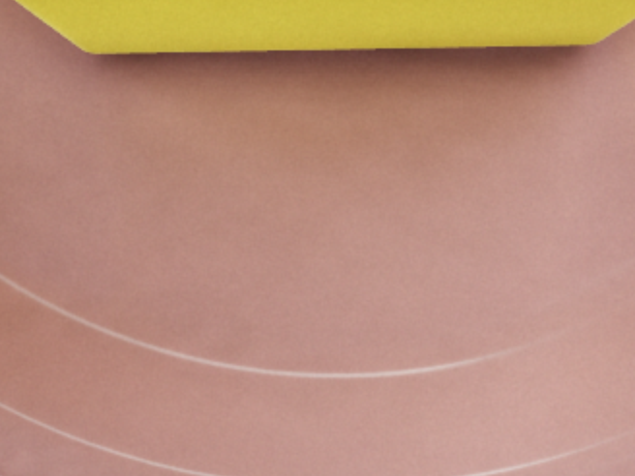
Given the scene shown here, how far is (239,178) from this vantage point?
0.301ft

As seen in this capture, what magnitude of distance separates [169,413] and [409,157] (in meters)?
0.038

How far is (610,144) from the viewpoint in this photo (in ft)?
0.299

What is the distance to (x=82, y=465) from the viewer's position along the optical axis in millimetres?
80

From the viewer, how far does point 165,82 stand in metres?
0.092

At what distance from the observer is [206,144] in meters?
0.092

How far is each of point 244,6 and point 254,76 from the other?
0.022 m

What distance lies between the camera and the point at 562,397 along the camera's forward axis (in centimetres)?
8.4

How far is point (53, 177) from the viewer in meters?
0.091

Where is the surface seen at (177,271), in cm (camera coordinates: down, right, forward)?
(0.4, -1.6, 9.1)

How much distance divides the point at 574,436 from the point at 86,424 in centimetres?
4.8

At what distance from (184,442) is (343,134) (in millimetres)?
38

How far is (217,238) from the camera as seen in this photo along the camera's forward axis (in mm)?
91

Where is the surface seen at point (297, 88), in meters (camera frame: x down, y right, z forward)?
(-0.017, -0.002, 0.092)

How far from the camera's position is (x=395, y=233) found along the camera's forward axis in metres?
0.091

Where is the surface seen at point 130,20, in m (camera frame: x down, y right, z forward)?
(-0.020, -0.017, 0.074)

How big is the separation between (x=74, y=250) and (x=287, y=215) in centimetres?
2.4

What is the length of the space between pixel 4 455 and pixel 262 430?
26mm
